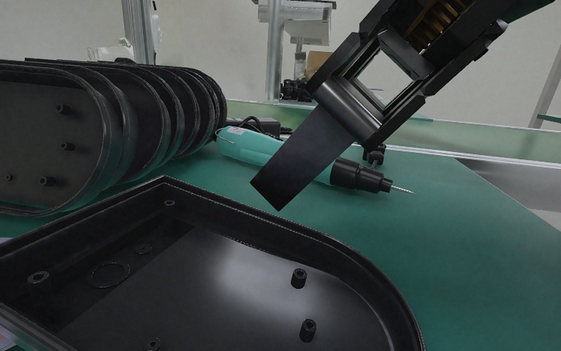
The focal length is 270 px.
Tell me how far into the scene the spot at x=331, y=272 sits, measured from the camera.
That's 6.6 in.

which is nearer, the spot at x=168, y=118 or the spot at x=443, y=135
the spot at x=168, y=118

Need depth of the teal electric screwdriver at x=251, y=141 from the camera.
13.4 in.

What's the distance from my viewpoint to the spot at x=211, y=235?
Somewhere near 7.3 in.

